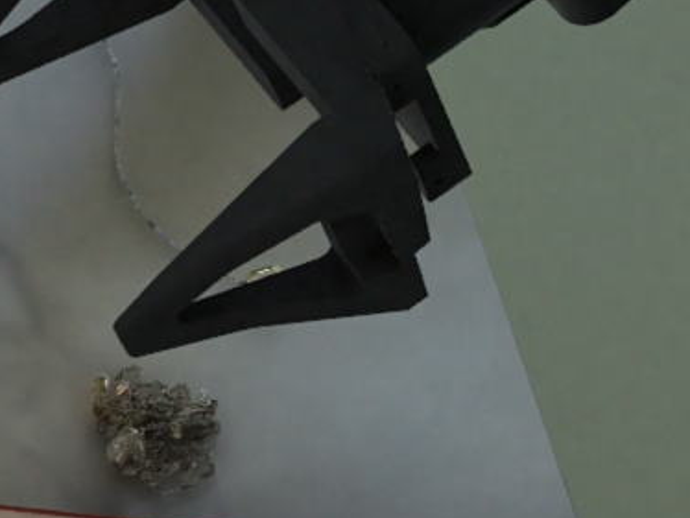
distant one of the surface at (543, 380), the surface at (155, 343) - the surface at (543, 380)
the surface at (198, 105) vs the surface at (578, 225) nearer - the surface at (198, 105)
measured depth of the surface at (635, 489) - 253cm
the surface at (434, 187) distance to camera - 145cm
the surface at (390, 380) z-depth - 155cm
